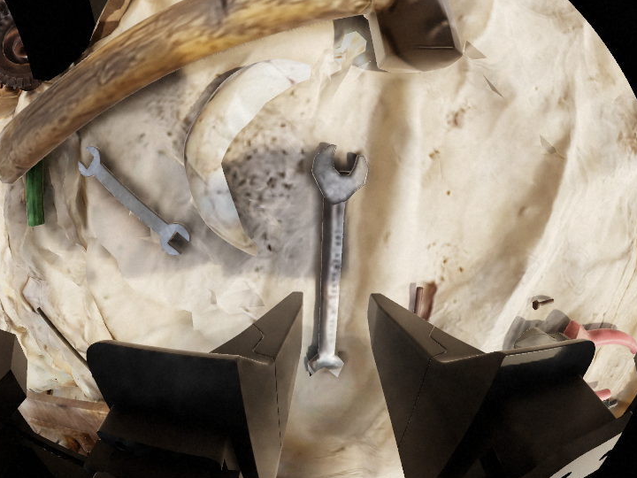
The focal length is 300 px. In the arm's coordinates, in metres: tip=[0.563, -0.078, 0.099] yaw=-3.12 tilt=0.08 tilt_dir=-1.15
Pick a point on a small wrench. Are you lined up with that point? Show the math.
Small wrench: at (162, 229)
Where the gripper would land: (332, 272)
Offset right in the image: about -0.087 m
Offset up in the image: about 0.021 m
Image right, in the arm's axes = (cos(yaw), sin(yaw)) = (cos(-3.12), sin(-3.12)) = (-1.000, -0.022)
Image up, in the arm's axes = (-sin(yaw), cos(yaw)) = (0.022, -1.000)
Move = offset right * image right + offset up * image up = -0.087 * (-1.000, -0.022) + 0.021 * (0.022, -1.000) = (0.087, -0.019) m
Goal = tip + move = (0.563, -0.078) + (0.087, -0.019) = (0.650, -0.097) m
Distance to move = sqrt(0.087^2 + (-0.019)^2) = 0.089 m
Lined up (within 0.02 m)? 0.089 >= 0.02, so no
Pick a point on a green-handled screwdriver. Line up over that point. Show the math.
Green-handled screwdriver: at (34, 209)
Where the gripper would land: (332, 272)
Offset right in the image: about -0.202 m
Offset up in the image: about 0.035 m
Image right, in the arm's axes = (cos(yaw), sin(yaw)) = (cos(-3.12), sin(-3.12)) = (-1.000, -0.022)
Image up, in the arm's axes = (-sin(yaw), cos(yaw)) = (0.022, -1.000)
Move = offset right * image right + offset up * image up = -0.202 * (-1.000, -0.022) + 0.035 * (0.022, -1.000) = (0.203, -0.031) m
Goal = tip + move = (0.563, -0.078) + (0.203, -0.031) = (0.766, -0.109) m
Distance to move = sqrt(0.203^2 + (-0.031)^2) = 0.205 m
Lined up already (within 0.02 m)? 0.205 >= 0.02, so no
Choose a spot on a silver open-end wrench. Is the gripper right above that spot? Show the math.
Silver open-end wrench: at (329, 182)
Where the gripper would land: (332, 272)
Offset right in the image: about -0.003 m
Offset up in the image: about 0.044 m
Image right, in the arm's axes = (cos(yaw), sin(yaw)) = (cos(-3.12), sin(-3.12)) = (-1.000, -0.022)
Image up, in the arm's axes = (-sin(yaw), cos(yaw)) = (0.022, -1.000)
Move = offset right * image right + offset up * image up = -0.003 * (-1.000, -0.022) + 0.044 * (0.022, -1.000) = (0.004, -0.044) m
Goal = tip + move = (0.563, -0.078) + (0.004, -0.044) = (0.567, -0.122) m
Distance to move = sqrt(0.004^2 + (-0.044)^2) = 0.044 m
Lined up (within 0.02 m)? 0.044 >= 0.02, so no
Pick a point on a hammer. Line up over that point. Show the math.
Hammer: at (203, 24)
Where the gripper would land: (332, 272)
Offset right in the image: about -0.059 m
Offset up in the image: about 0.117 m
Image right, in the arm's axes = (cos(yaw), sin(yaw)) = (cos(-3.12), sin(-3.12)) = (-1.000, -0.022)
Image up, in the arm's axes = (-sin(yaw), cos(yaw)) = (0.022, -1.000)
Move = offset right * image right + offset up * image up = -0.059 * (-1.000, -0.022) + 0.117 * (0.022, -1.000) = (0.062, -0.116) m
Goal = tip + move = (0.563, -0.078) + (0.062, -0.116) = (0.625, -0.194) m
Distance to move = sqrt(0.062^2 + (-0.116)^2) = 0.132 m
Lined up already (within 0.02 m)? 0.132 >= 0.02, so no
